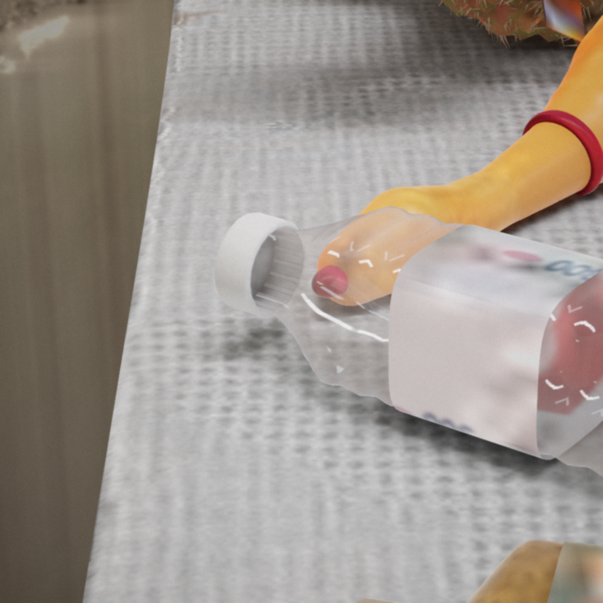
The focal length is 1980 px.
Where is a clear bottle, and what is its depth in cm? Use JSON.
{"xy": [383, 330], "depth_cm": 54.4}
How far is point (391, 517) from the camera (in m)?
0.514
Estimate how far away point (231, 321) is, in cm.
62.1
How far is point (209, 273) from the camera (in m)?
0.655
